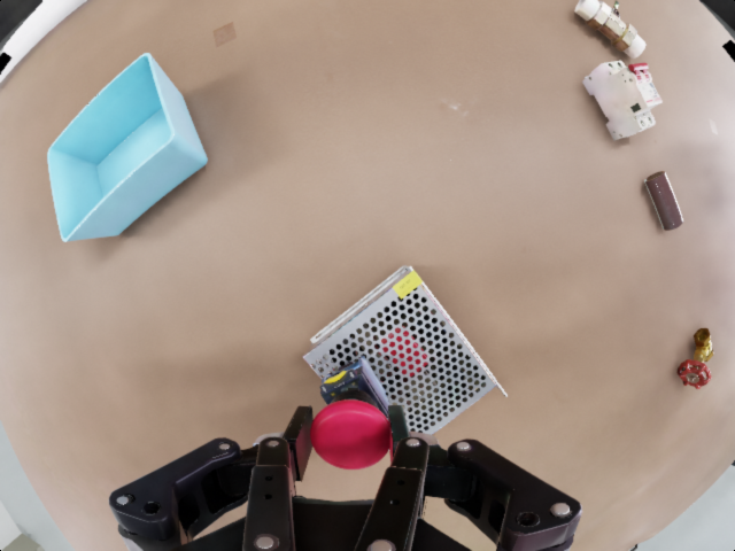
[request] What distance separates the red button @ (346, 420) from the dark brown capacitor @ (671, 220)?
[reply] 37.1 centimeters
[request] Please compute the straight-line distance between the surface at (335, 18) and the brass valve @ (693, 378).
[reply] 57.7 centimeters
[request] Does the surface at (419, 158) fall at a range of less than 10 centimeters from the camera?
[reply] No
